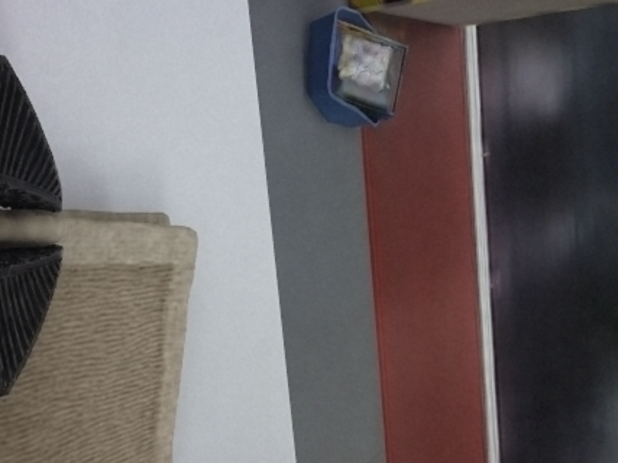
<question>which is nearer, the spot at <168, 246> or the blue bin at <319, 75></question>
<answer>the spot at <168, 246></answer>
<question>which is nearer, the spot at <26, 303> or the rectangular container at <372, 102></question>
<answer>the spot at <26, 303></answer>
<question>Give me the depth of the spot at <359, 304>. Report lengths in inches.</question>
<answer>82.0 inches</answer>
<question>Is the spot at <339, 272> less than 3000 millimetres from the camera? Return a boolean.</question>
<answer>true</answer>
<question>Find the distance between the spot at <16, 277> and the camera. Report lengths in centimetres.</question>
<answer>16.6 centimetres</answer>
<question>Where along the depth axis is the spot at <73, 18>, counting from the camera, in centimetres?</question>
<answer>27.6 centimetres</answer>
